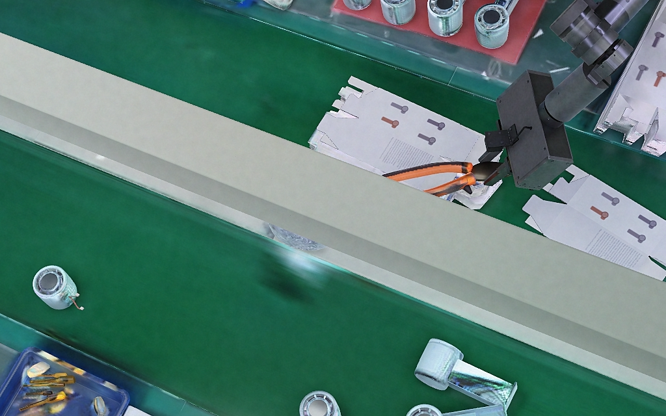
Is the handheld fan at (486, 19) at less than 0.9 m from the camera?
no
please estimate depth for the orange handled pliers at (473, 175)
about 1.79 m
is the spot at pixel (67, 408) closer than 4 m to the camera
yes
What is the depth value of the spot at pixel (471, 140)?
about 1.91 m
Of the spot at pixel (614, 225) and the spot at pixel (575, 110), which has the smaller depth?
the spot at pixel (575, 110)
